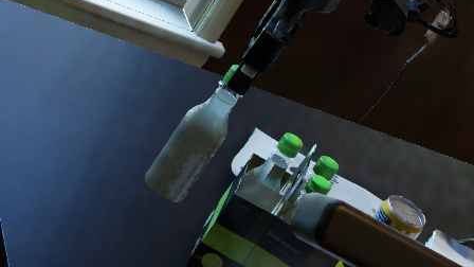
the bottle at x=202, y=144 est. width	0.05 m
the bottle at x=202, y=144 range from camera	1.66 m
